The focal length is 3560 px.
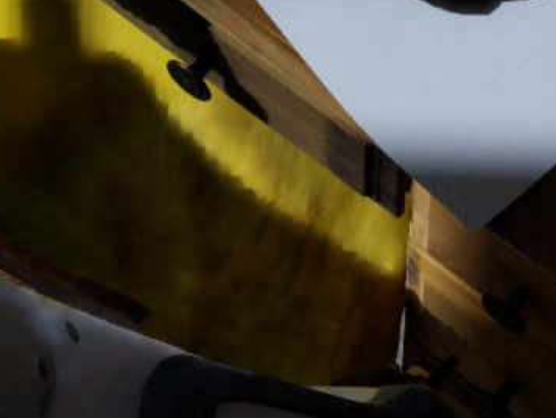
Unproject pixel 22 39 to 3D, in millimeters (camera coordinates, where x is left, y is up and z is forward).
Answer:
(155, 102, 2159)

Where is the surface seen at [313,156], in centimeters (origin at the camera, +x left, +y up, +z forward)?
(-2.0, 3.0, 201.6)

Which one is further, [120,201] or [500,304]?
[120,201]

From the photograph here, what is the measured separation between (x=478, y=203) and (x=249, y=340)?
1.017 ft

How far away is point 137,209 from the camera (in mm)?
2134

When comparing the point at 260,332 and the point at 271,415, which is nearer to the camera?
the point at 271,415

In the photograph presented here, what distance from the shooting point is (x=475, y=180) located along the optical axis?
186.4 centimetres

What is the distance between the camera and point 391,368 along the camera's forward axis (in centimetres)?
205.9

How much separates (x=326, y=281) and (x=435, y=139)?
268mm

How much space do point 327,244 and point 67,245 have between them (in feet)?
0.520

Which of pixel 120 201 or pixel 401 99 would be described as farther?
pixel 120 201

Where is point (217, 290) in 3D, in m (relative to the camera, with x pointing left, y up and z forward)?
(0.036, -0.049, 2.136)

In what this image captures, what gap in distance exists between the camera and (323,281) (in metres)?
2.123

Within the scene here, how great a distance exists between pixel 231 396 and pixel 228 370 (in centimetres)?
1.4

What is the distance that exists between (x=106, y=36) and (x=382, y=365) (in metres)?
0.270

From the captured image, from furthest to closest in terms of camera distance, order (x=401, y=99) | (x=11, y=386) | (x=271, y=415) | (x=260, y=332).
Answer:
(x=260, y=332) > (x=401, y=99) > (x=271, y=415) > (x=11, y=386)

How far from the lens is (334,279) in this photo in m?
2.125

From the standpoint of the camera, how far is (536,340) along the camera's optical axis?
6.723ft

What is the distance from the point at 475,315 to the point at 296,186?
142mm

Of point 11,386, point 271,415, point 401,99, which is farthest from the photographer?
point 401,99

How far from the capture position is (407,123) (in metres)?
1.877

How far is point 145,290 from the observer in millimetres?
2142

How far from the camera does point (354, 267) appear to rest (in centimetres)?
213.1
